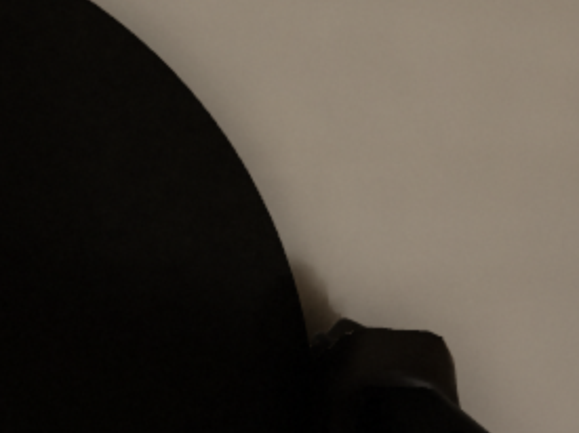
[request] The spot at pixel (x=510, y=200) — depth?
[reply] About 12.2 centimeters.
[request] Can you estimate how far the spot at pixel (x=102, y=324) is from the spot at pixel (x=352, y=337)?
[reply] About 2.9 centimeters.
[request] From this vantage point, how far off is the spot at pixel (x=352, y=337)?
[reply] About 8.5 centimeters.
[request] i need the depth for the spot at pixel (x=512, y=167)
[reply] About 12.4 centimeters.
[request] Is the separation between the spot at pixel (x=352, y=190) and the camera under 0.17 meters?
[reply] Yes.
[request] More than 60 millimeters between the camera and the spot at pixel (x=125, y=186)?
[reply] Yes.
